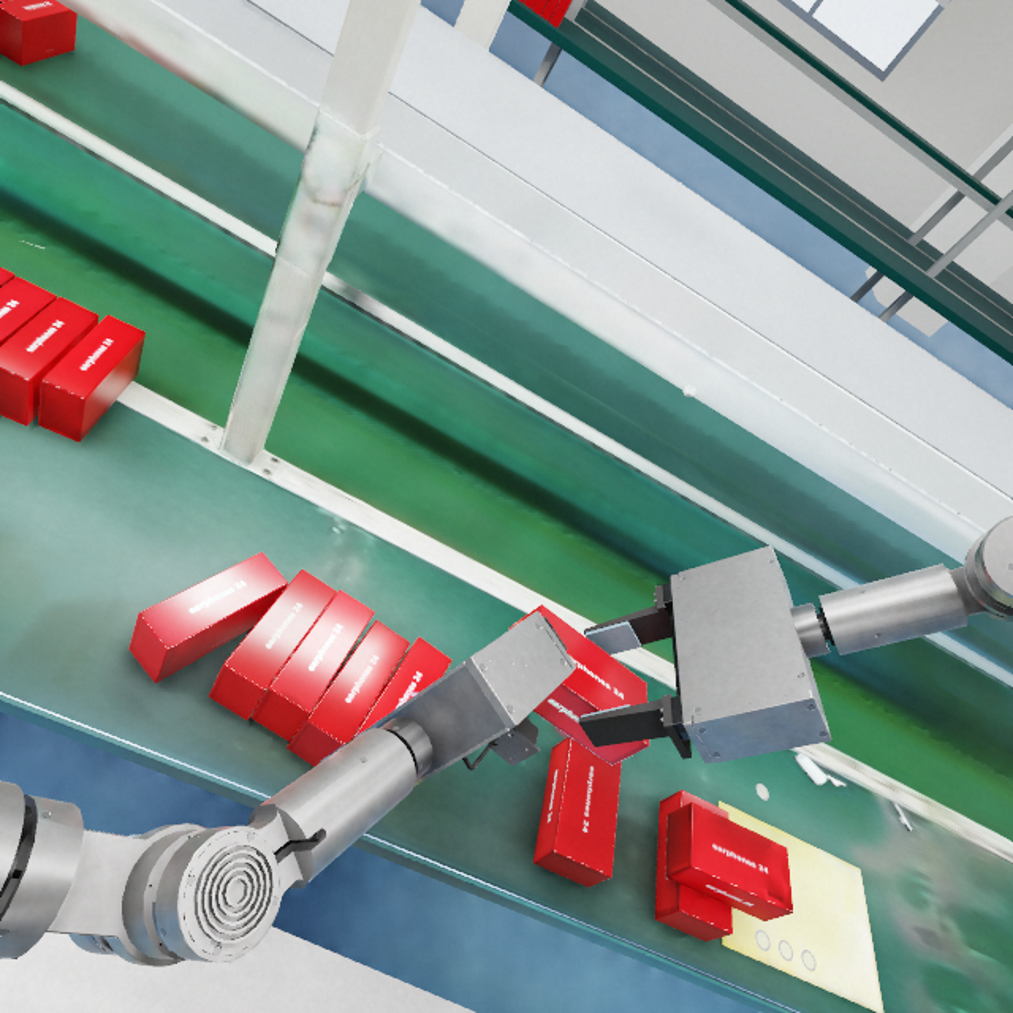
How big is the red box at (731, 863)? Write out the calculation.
Real span ≈ 13.1 cm
Edges: (666, 834), (791, 890)
Span in pixels = sqrt((791 - 666)^2 + (890 - 834)^2) = 137 px
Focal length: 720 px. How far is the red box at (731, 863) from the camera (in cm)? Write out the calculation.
Depth = focal length * real span / span in pixels = 720 * 13.1 / 137 = 68.8 cm
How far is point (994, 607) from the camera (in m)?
0.421
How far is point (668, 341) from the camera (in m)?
0.681
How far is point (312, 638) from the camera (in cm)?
63.9
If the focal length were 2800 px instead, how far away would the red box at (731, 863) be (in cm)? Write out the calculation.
Depth = focal length * real span / span in pixels = 2800 * 13.1 / 137 = 267.7 cm
